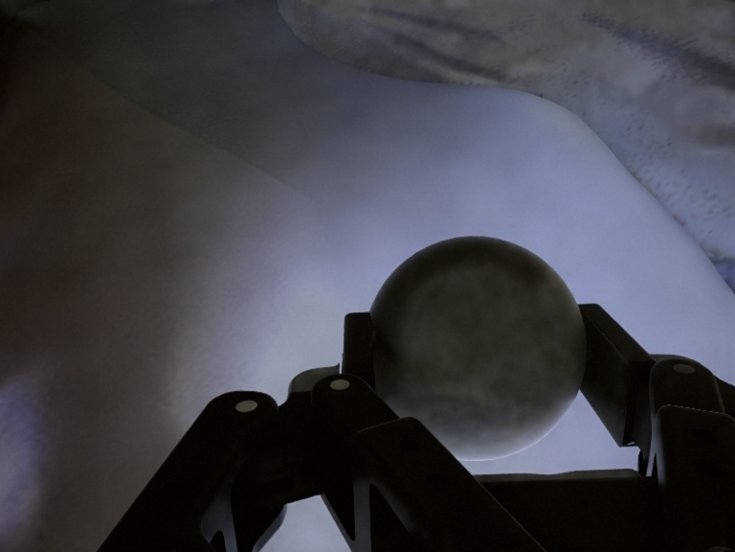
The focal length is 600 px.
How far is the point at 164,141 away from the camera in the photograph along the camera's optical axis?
408 mm

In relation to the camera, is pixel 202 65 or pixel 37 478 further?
pixel 202 65

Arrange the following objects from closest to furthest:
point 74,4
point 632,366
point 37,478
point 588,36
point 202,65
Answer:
point 632,366 < point 37,478 < point 588,36 < point 202,65 < point 74,4

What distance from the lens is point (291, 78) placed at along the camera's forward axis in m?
0.473

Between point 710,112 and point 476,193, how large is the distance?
143 millimetres

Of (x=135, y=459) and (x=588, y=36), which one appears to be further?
(x=588, y=36)

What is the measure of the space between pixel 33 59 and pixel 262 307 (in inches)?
13.40

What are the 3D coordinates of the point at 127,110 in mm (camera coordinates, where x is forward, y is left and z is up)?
(438, 175, 121)

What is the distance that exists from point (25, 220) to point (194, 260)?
4.56 inches

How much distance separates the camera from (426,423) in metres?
0.144

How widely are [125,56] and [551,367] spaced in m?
0.468

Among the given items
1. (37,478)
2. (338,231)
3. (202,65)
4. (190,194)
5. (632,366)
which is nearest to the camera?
(632,366)

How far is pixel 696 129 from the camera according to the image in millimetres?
350

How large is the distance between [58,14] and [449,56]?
0.350 metres

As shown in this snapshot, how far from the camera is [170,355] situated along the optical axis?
0.284 meters

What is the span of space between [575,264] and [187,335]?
20.2 centimetres

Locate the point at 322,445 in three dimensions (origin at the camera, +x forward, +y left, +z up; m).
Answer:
(0.117, 0.009, -0.033)

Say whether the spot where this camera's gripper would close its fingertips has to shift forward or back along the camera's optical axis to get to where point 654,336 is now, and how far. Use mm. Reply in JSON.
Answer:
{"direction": "forward", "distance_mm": 107}

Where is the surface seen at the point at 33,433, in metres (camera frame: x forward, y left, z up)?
(0.261, 0.146, -0.069)

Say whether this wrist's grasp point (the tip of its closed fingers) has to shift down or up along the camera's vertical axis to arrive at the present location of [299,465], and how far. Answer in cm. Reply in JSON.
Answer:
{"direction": "down", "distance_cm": 2.0}

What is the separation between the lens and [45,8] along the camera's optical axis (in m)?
0.547

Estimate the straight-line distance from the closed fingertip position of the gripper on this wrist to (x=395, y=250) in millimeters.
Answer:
160

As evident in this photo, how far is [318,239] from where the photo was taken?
336 mm

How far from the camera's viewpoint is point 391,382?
0.481 ft

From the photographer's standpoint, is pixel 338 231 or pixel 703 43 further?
pixel 703 43

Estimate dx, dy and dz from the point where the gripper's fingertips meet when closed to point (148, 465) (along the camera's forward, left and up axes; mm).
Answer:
(72, 118, -60)

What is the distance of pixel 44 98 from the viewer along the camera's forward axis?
1.479 feet
